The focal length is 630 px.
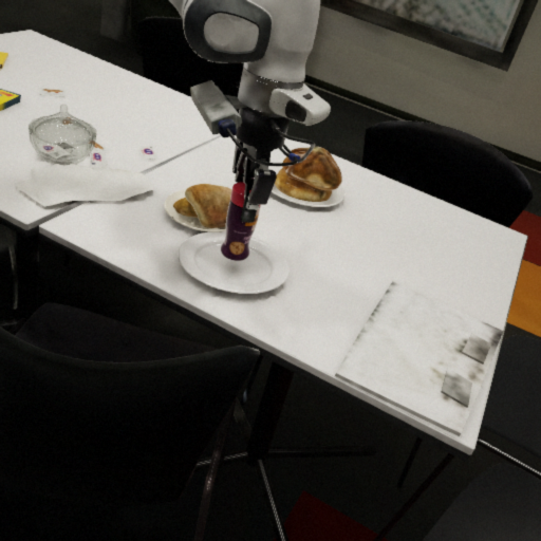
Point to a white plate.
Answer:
(258, 266)

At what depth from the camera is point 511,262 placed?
130.5 centimetres

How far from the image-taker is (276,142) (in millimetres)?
910

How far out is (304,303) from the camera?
3.364 ft

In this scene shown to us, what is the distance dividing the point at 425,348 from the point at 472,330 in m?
0.122

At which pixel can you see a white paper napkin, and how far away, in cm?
[110, 184], 119.5 cm

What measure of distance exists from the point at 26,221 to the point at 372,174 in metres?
0.821

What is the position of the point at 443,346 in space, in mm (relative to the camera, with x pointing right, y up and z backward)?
(275, -120, -1001)

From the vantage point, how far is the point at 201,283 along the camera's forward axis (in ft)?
3.308

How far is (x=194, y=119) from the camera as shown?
1.559 meters

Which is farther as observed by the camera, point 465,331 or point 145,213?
point 145,213

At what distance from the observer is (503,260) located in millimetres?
1304

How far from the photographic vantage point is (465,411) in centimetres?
88.5

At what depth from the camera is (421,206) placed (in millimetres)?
1433

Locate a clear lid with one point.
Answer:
[77, 132]

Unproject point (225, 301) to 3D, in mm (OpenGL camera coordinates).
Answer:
(-70, -49, -984)

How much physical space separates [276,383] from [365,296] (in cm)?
43.6

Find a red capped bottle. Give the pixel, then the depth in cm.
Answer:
(237, 241), 100.7 cm

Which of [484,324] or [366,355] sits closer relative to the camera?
[366,355]

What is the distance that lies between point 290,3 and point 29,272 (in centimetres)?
115.7

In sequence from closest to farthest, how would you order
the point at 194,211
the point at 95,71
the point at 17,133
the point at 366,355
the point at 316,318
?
the point at 366,355 < the point at 316,318 < the point at 194,211 < the point at 17,133 < the point at 95,71
